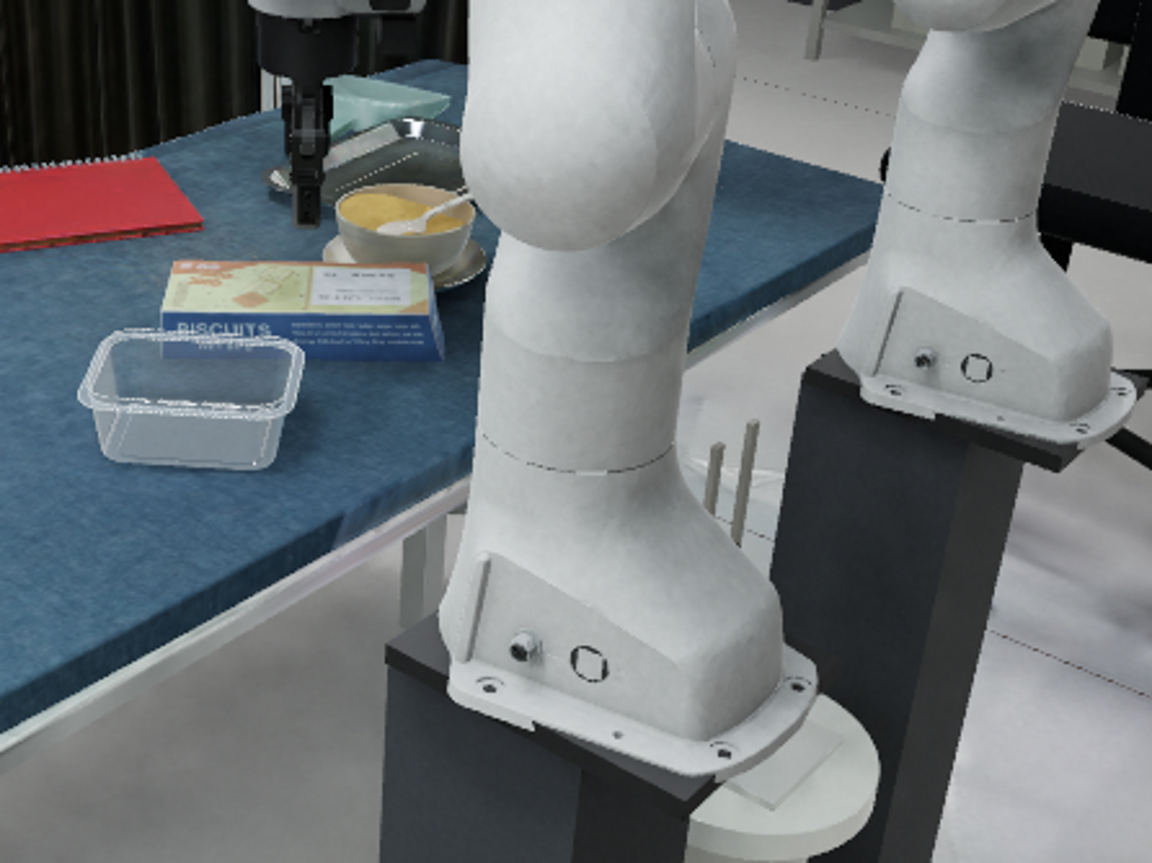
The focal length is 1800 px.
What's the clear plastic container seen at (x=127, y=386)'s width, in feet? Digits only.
0.5
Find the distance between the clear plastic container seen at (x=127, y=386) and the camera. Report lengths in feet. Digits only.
4.3
